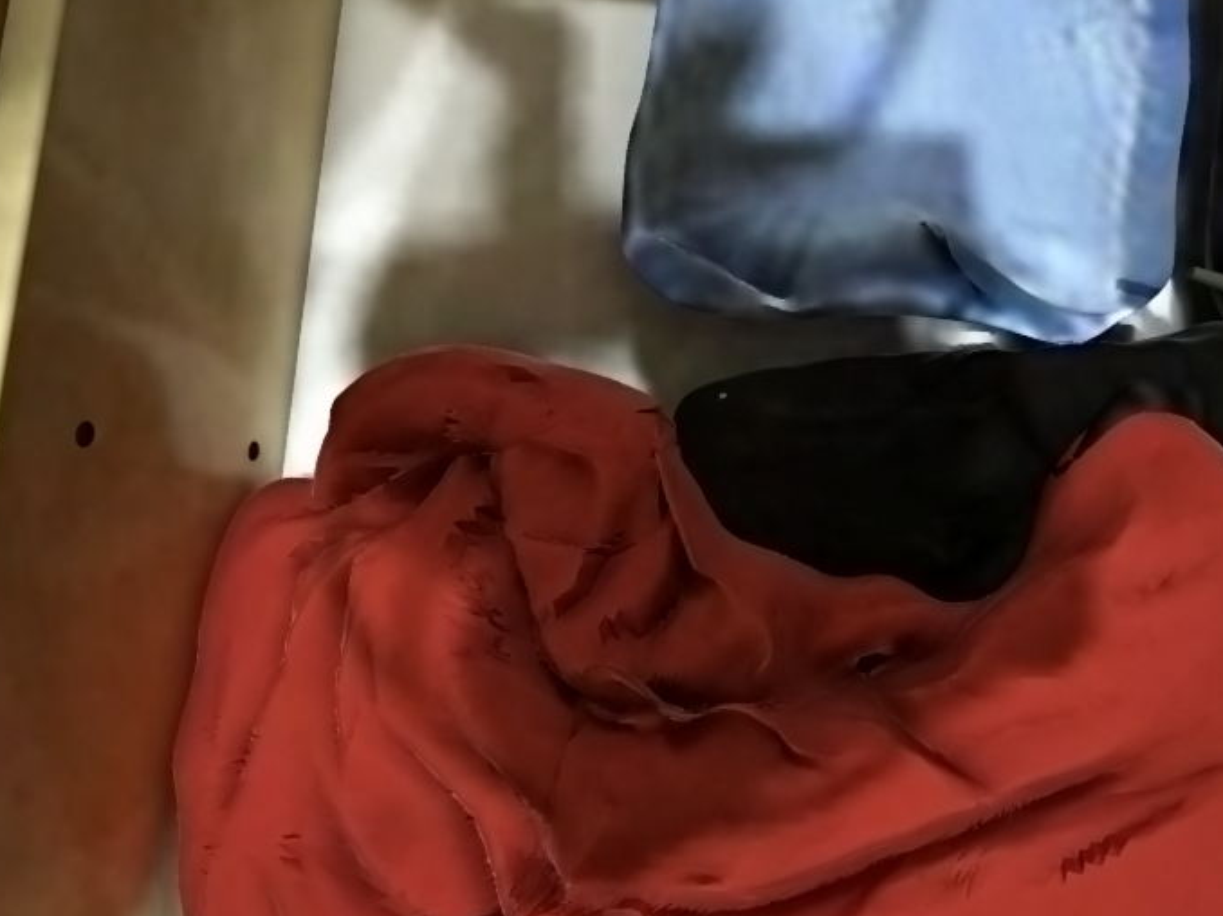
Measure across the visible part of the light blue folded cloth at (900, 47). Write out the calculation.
Real size ≈ 20.5 cm
Edges: (654, 26), (1190, 73)
Size in pixels = sqrt((1190 - 654)^2 + (73 - 26)^2) = 538 px
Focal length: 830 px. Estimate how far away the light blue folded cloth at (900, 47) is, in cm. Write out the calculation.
Depth = focal length * real size / size in pixels = 830 * 20.5 / 538 = 31.6 cm
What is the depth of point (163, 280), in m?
0.24
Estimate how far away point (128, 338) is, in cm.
22.5
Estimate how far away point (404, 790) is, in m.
0.24
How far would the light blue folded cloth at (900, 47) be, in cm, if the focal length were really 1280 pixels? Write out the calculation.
Depth = focal length * real size / size in pixels = 1280 * 20.5 / 538 = 48.8 cm
